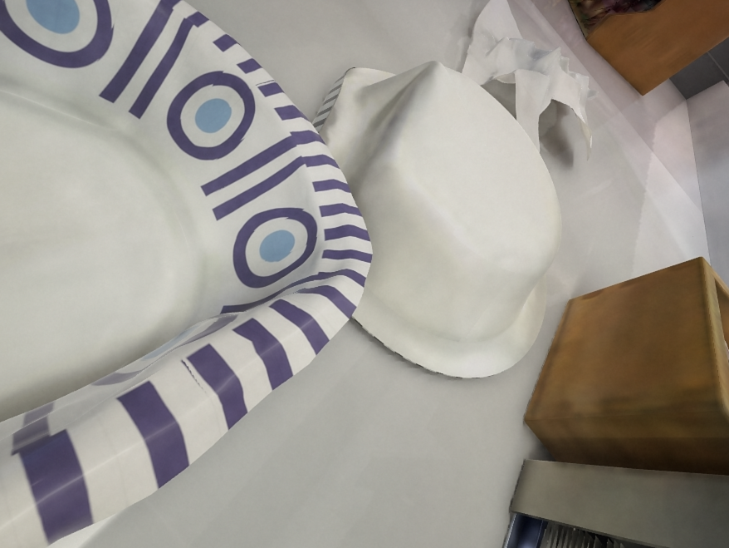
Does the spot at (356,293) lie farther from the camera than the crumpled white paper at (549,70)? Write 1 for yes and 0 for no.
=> 0
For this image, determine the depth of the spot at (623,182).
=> 338 millimeters from the camera.
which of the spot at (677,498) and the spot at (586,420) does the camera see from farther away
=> Farther: the spot at (586,420)
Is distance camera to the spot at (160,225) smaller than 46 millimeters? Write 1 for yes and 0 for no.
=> 0
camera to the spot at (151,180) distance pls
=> 96 millimeters.
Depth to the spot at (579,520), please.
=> Maybe 97 millimeters.
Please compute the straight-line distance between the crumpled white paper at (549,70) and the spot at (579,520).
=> About 272 millimeters, straight-line.
